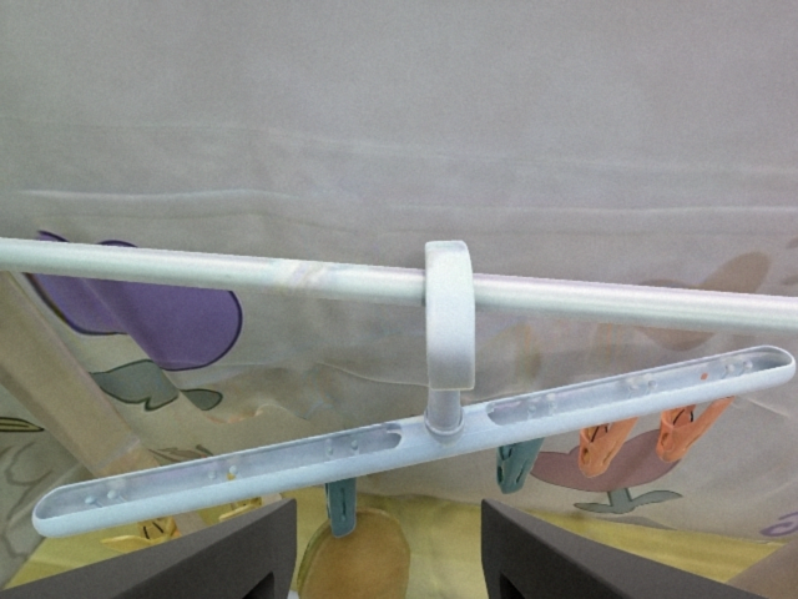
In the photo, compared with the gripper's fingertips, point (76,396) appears higher.
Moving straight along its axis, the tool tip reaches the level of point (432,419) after 8.6 centimeters.
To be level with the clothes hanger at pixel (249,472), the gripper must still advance 9.9 centimeters.
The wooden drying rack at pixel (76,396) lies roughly 22.0 centimeters from the fingertips.
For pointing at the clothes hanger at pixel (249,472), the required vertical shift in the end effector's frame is down.
